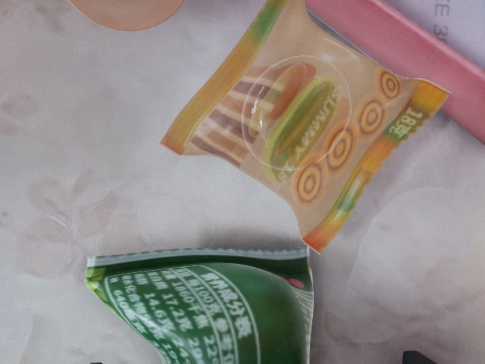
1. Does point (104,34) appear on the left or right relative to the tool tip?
left
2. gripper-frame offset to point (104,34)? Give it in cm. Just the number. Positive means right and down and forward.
(-4.2, -7.8, 5.0)
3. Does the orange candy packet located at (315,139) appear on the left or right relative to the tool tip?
right
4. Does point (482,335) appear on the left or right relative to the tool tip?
right
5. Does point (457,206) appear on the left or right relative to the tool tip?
right
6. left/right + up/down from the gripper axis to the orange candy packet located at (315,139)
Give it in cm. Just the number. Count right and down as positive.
(1.5, -5.5)
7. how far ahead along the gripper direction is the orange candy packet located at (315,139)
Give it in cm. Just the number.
1.7
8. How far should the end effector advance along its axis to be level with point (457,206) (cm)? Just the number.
3.2
